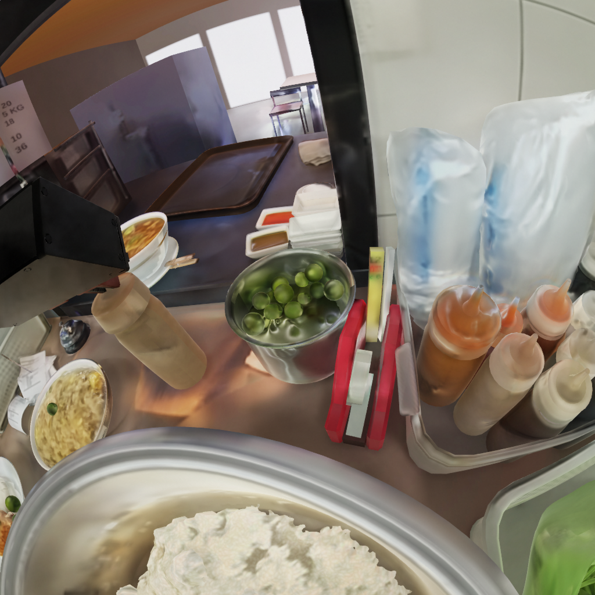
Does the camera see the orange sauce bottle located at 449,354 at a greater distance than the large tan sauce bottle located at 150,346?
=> no
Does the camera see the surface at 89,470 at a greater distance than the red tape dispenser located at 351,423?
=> no
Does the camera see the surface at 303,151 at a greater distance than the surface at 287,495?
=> yes
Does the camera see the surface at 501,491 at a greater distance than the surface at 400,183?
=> no
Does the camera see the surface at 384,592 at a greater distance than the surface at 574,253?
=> no
